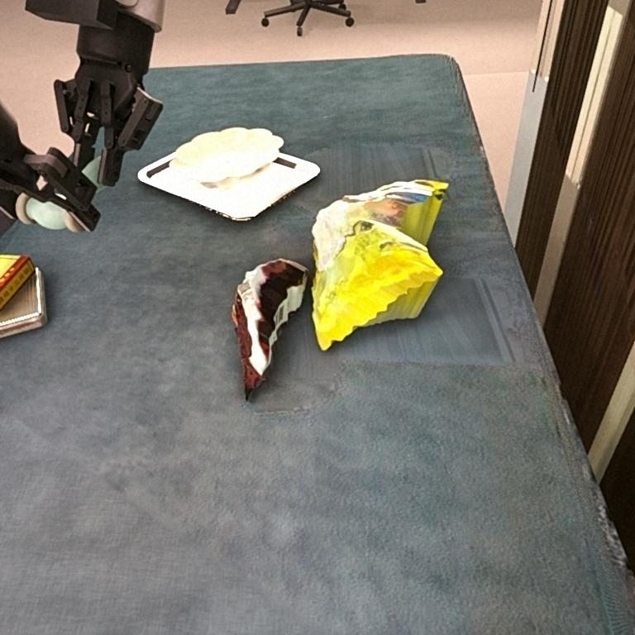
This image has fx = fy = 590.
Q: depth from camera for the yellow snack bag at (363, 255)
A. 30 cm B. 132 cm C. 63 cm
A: C
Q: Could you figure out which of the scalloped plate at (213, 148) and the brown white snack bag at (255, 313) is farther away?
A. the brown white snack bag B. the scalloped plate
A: B
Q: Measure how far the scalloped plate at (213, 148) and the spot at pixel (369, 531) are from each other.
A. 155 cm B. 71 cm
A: B
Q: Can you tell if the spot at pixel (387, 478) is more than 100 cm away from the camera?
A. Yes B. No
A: B
